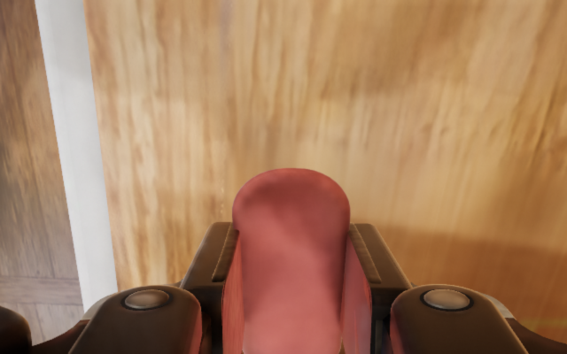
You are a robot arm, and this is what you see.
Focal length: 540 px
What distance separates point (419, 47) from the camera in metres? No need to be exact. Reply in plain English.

I'd estimate 0.16 m.

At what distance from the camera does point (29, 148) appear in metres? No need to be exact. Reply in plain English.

I'd estimate 0.99 m.

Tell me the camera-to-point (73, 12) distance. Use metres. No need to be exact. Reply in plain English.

0.16 m or so.

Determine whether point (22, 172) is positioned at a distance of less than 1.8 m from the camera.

yes

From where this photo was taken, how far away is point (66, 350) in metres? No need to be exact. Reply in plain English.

Roughly 0.06 m from the viewpoint.

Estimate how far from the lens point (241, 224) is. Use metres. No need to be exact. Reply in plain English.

0.10 m from the camera.

